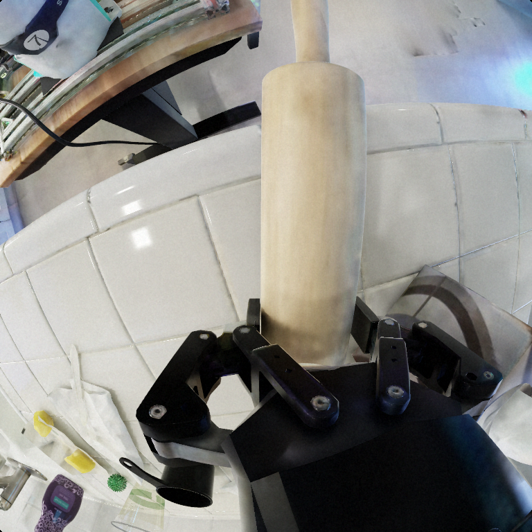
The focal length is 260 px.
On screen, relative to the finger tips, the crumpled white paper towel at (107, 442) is lower.
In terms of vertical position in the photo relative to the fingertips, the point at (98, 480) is further down.
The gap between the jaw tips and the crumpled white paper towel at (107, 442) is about 35.6 centimetres.
